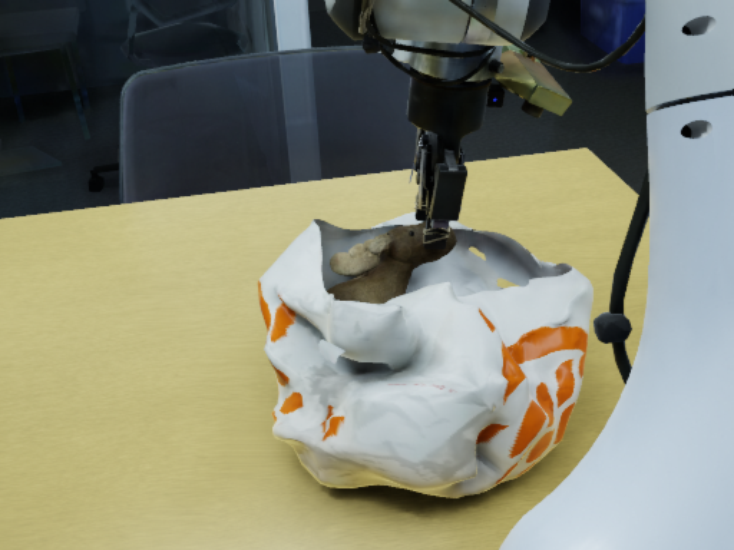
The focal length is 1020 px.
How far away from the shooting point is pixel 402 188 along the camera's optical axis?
1485mm

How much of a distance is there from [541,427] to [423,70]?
336 mm

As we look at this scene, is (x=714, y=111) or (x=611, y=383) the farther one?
(x=611, y=383)

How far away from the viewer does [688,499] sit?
0.334 m

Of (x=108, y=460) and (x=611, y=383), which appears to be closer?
(x=108, y=460)

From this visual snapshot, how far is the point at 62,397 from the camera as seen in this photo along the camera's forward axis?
106.0 cm

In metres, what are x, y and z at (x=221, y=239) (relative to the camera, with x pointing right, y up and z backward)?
(-0.194, 0.047, -1.363)

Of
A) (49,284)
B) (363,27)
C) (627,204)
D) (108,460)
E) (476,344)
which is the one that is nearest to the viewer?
(363,27)

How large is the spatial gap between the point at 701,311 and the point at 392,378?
0.552 meters

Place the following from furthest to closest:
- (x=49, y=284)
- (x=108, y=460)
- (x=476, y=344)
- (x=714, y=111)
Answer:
1. (x=49, y=284)
2. (x=108, y=460)
3. (x=476, y=344)
4. (x=714, y=111)

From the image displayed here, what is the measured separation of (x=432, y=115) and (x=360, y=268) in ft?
0.585

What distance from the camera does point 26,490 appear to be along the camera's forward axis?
93.4 centimetres

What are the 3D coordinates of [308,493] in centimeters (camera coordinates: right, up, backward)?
(-5.2, -19.6, -91.5)

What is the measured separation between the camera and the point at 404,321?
86.4cm

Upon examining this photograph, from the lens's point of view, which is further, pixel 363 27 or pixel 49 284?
pixel 49 284

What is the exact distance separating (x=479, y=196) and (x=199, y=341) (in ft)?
1.633

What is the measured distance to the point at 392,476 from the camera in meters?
0.837

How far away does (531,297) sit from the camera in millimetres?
986

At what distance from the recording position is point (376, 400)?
840 mm

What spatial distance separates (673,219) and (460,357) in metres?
0.515

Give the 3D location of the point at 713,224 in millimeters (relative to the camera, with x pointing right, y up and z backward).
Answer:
(116, 17, -343)

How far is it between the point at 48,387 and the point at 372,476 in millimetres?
407

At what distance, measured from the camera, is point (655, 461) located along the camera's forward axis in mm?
346
